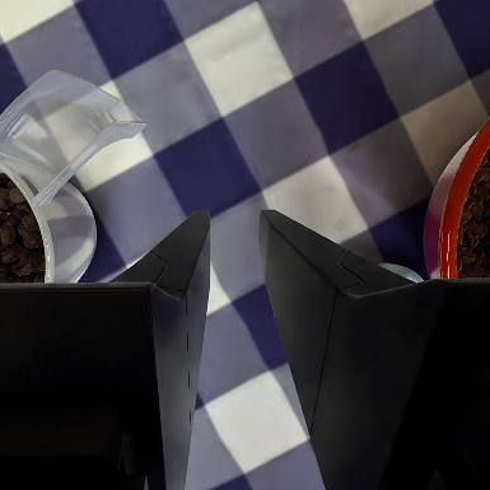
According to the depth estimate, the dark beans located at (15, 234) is 6.9 inches from the camera.
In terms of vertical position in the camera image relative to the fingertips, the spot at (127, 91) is further up.
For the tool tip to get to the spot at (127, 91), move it 1.9 inches left, 0.9 inches up and 4.2 inches forward.
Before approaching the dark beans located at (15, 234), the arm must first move 3.7 inches left and 1.3 inches down.
